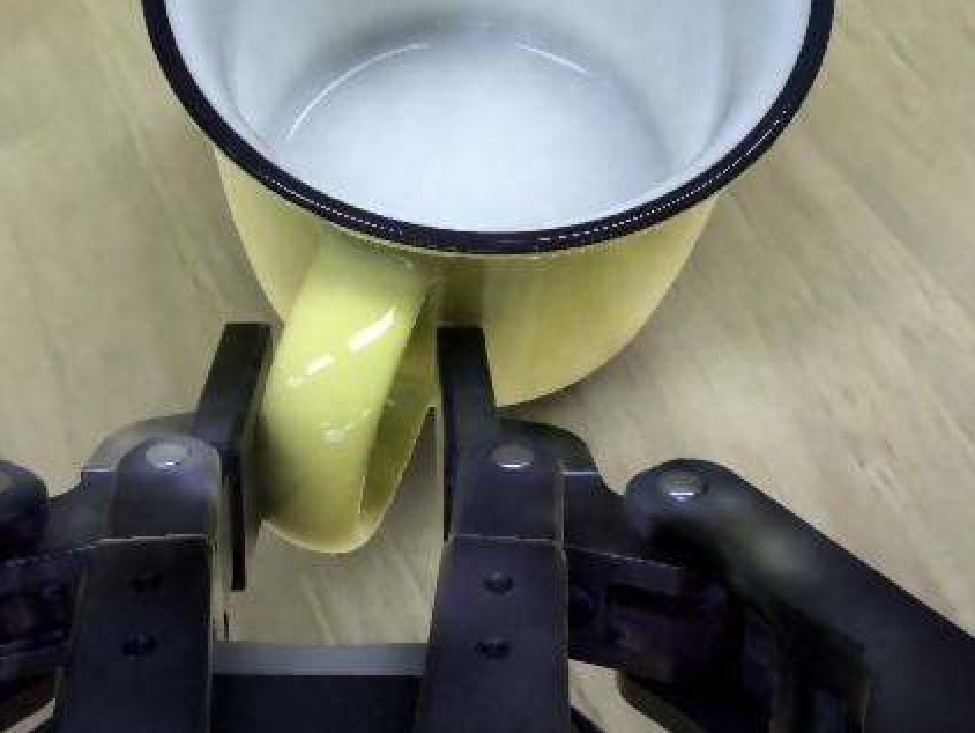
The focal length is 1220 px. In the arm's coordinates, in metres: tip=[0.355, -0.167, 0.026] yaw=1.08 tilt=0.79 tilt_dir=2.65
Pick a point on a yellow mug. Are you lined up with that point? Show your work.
Yellow mug: pixel (458, 130)
Spot straight below the gripper: (359, 423)
Error right in the image ≈ 0.018 m
Error up in the image ≈ 0.064 m
Image right, in the arm's axes = (cos(yaw), sin(yaw)) = (cos(1.08), sin(1.08)) = (0.471, 0.882)
Image up, in the arm's axes = (-sin(yaw), cos(yaw)) = (-0.882, 0.471)
Move = error right * image right + error up * image up = 0.018 * (0.471, 0.882) + 0.064 * (-0.882, 0.471) = (-0.048, 0.046) m
Goal = tip + move = (0.355, -0.167) + (-0.048, 0.046) = (0.307, -0.121) m
Length of the move = sqrt((-0.048)^2 + 0.046^2) = 0.066 m
Lined up (within 0.02 m)? 0.066 >= 0.02, so no
